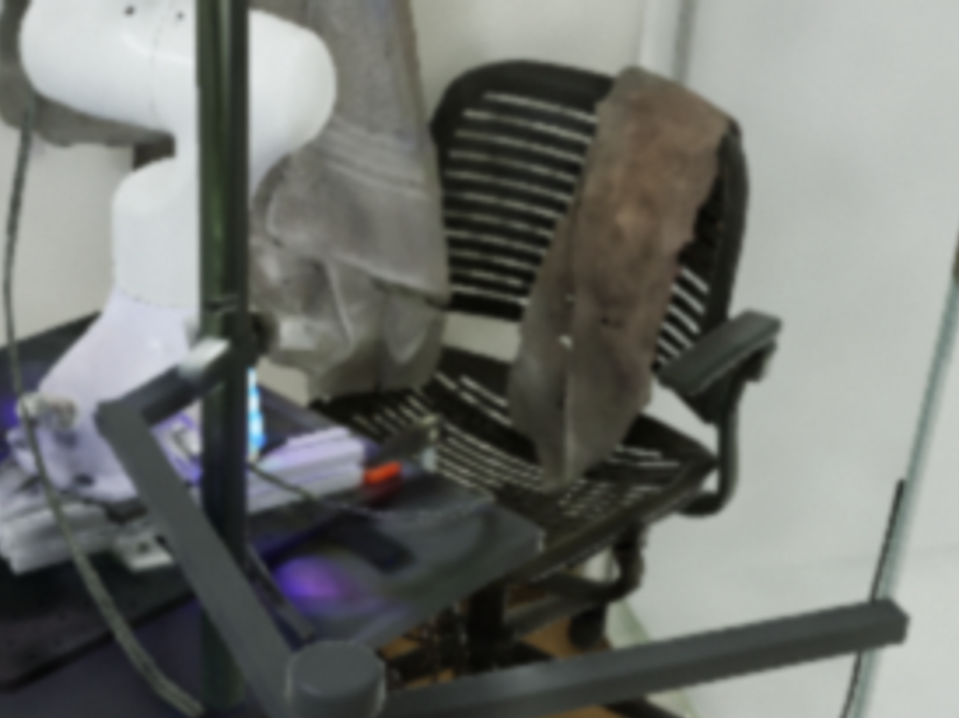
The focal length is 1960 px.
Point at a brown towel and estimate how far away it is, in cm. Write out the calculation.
Position in the image: (621, 243)
Edges: (544, 493), (687, 87)
Size in the image = sqrt((687 - 544)^2 + (493 - 87)^2) = 430 px
Actual size: about 52.8 cm
Depth = focal length * actual size / size in the image = 1960 * 52.8 / 430 = 240.7 cm
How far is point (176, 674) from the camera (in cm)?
156.2
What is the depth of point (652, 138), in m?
2.390
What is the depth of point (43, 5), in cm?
155.0
